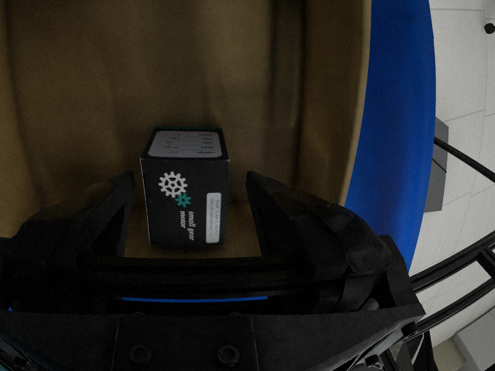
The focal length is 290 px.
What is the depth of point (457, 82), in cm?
91.0
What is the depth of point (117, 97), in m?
0.18
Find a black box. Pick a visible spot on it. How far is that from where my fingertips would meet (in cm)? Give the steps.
Where the fingertips would meet: at (190, 175), depth ≈ 16.3 cm
Black box: at (176, 193), depth ≈ 15.2 cm
Forward = object depth - fingertip depth = 15.2 - 16.3 = -1.1 cm
Right of the fingertips ≈ -0.7 cm
Down from the fingertips ≈ 0.9 cm
Total distance = sqrt(forward^2 + right^2 + down^2) = sqrt((-1.1)^2 + (-0.7)^2 + 0.9^2) = 1.6 cm
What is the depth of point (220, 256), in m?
0.17
